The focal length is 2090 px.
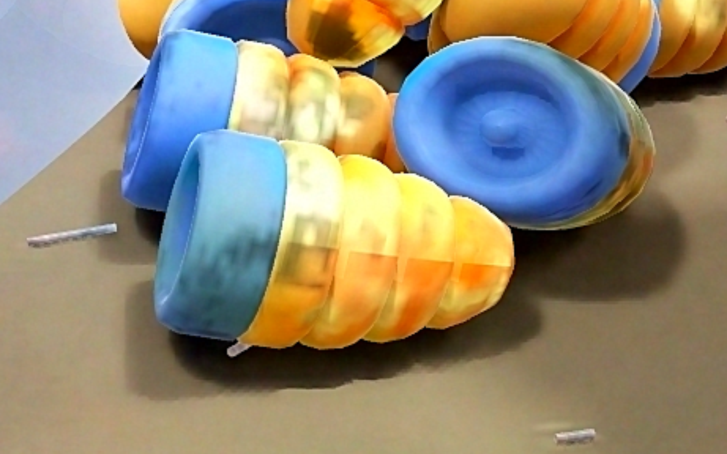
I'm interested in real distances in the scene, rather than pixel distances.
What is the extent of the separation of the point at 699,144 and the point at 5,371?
9.8 cm

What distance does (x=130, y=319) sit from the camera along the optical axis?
213mm

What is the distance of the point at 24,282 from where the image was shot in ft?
0.719

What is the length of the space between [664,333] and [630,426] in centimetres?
2.0

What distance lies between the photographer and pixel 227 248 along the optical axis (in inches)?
7.61

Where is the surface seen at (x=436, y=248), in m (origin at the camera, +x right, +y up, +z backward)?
(0.007, -0.002, -0.201)

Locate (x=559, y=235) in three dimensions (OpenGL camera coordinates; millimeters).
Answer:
(22, -1, -233)

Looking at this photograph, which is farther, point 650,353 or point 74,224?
point 74,224

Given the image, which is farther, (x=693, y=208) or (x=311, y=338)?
(x=693, y=208)

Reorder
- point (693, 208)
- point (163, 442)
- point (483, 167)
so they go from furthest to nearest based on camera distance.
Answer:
point (693, 208) → point (483, 167) → point (163, 442)

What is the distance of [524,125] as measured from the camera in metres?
0.216

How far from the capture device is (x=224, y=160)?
0.198m

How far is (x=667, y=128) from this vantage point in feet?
0.862

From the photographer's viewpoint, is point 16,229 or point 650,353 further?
point 16,229

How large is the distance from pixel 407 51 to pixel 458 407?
9.6 cm

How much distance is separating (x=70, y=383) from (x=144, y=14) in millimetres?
76

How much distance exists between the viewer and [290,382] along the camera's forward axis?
0.202 m

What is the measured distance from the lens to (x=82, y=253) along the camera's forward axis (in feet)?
0.741

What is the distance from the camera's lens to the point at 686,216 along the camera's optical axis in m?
0.239

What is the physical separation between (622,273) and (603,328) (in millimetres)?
13

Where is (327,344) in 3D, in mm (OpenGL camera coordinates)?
(-3, -11, -201)

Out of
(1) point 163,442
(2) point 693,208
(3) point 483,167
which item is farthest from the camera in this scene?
(2) point 693,208

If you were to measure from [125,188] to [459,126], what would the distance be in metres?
0.037
